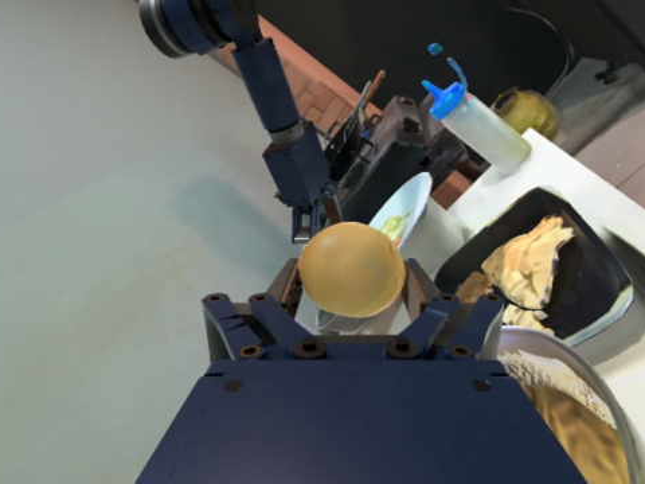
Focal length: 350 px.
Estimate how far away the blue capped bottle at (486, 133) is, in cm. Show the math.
True span ≈ 14.7 cm
Edges: (455, 107), (522, 164)
Span in the image = sqrt((522 - 455)^2 + (164 - 107)^2) = 88 px
Depth = focal length * true span / span in the image = 350 * 14.7 / 88 = 58.5 cm
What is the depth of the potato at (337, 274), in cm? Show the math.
True span ≈ 5.4 cm
Edges: (303, 286), (400, 254)
Span in the image = sqrt((400 - 303)^2 + (286 - 254)^2) = 102 px
Depth = focal length * true span / span in the image = 350 * 5.4 / 102 = 18.5 cm
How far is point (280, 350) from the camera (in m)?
0.12
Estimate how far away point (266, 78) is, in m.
0.38
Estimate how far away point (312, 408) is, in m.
0.08
